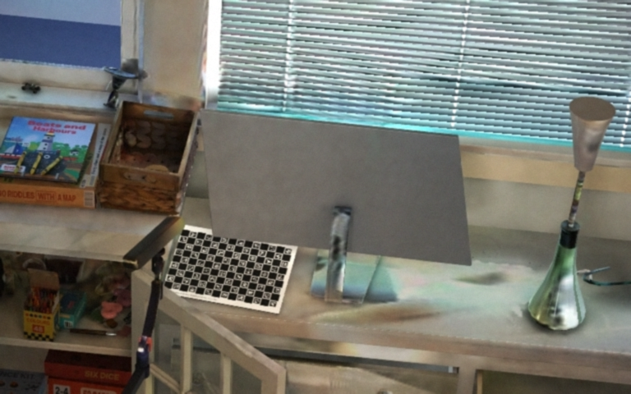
Looking through the camera, the yellow crayon box seen at (x=45, y=325) is about 15.1 feet away.
Straight-line distance, the green table lamp seen at (x=589, y=121) to the yellow crayon box seen at (x=45, y=325): 4.7 feet.
The z-distance from the camera to point (x=430, y=241) is 14.8 feet.
